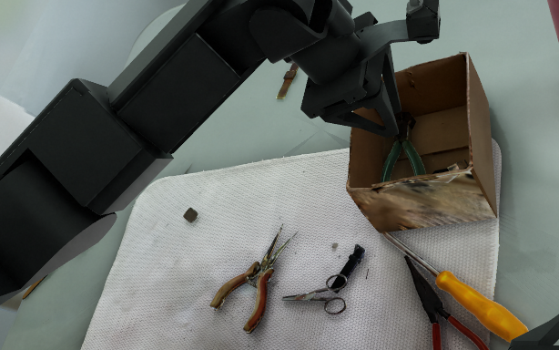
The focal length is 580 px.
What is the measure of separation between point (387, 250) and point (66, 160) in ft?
1.200

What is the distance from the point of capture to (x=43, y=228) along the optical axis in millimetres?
518

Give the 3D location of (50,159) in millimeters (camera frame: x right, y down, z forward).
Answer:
(-207, -14, 520)

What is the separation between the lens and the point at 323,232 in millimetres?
735

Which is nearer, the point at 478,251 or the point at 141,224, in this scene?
the point at 478,251

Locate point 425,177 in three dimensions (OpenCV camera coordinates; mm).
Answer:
(145, 2, 587)

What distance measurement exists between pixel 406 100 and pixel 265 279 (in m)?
0.282

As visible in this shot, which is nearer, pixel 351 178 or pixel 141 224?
pixel 351 178

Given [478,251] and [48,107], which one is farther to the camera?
[478,251]

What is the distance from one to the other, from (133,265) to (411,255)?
452mm

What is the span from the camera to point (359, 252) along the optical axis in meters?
0.683

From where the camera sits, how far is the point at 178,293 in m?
0.811

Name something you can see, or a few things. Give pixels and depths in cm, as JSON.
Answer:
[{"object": "needle-nose pliers", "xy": [254, 321], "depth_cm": 70.1}, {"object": "green handled cutters", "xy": [408, 119], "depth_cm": 73.0}, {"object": "black watch strap", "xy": [360, 254], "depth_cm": 68.1}, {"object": "small silver scissors", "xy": [309, 295], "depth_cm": 68.8}, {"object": "orange handled screwdriver", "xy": [458, 291], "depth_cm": 58.2}]

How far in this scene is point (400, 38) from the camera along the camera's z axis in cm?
50.1

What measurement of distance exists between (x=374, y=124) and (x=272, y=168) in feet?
0.929

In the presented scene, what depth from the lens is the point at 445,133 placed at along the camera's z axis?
706 mm

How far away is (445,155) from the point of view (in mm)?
694

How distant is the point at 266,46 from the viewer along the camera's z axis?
0.503m
